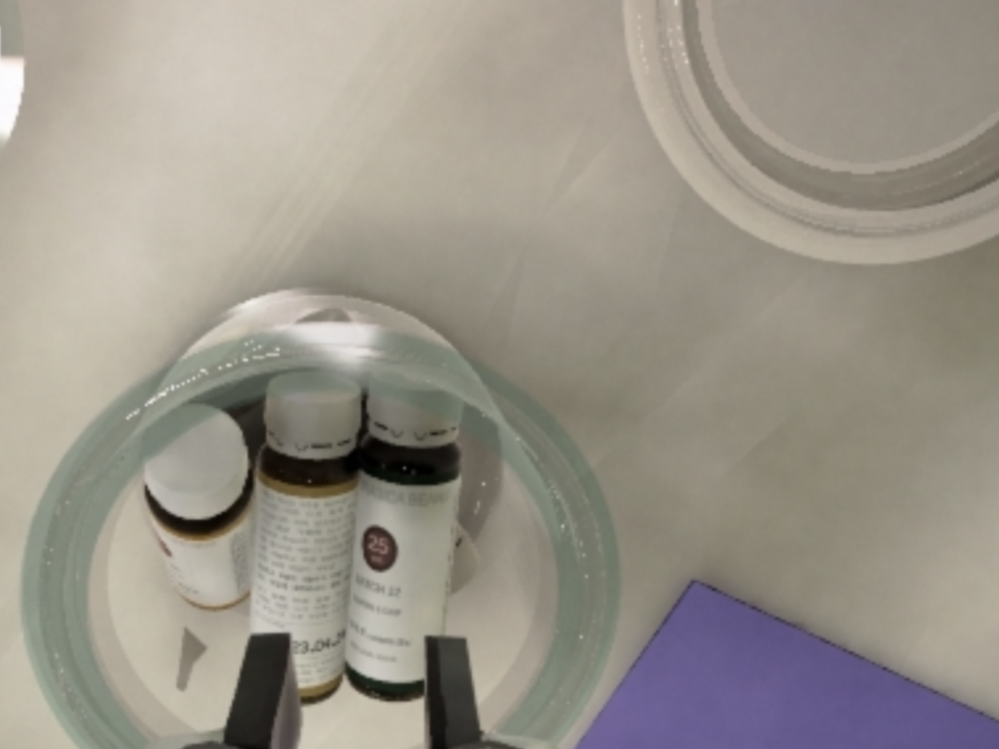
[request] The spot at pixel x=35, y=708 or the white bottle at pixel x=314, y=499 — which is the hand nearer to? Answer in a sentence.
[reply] The hand is nearer to either the spot at pixel x=35, y=708 or the white bottle at pixel x=314, y=499, and that one is the white bottle at pixel x=314, y=499.
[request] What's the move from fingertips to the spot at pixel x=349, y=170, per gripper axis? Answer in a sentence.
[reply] The gripper-frame move from the fingertips to the spot at pixel x=349, y=170 is 0.5 cm left, 8.0 cm up and 10.9 cm forward.
